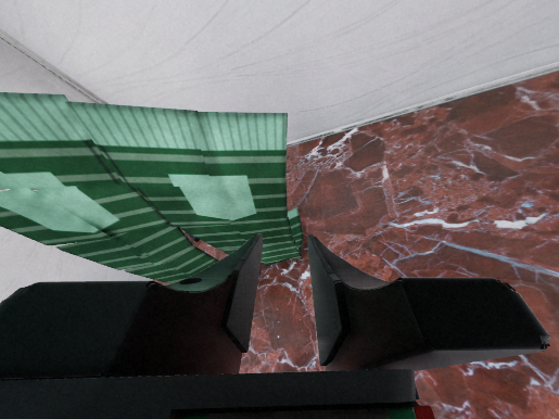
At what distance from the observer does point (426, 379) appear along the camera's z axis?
0.252m

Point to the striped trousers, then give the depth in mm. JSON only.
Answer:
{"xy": [193, 175], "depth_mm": 202}

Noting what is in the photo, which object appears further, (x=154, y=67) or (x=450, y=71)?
(x=154, y=67)

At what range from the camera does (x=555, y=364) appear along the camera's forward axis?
0.195 meters

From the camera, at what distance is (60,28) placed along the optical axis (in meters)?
0.531

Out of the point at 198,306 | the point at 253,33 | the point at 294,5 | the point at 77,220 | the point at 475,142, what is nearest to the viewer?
the point at 198,306

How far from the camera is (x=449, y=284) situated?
0.104 ft

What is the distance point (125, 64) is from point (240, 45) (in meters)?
0.330

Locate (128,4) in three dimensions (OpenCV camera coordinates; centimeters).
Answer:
(-29.1, -40.7, 44.4)

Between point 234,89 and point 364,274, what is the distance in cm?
60.6

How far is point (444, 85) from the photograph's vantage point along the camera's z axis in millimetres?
412

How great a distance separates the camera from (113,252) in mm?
292

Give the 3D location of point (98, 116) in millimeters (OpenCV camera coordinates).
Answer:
(-122, -64, 157)

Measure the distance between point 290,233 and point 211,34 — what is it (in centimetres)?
45.7

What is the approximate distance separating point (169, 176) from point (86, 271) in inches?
26.83

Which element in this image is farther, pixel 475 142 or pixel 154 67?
pixel 154 67

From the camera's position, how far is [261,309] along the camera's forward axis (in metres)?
0.446

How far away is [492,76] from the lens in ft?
1.227
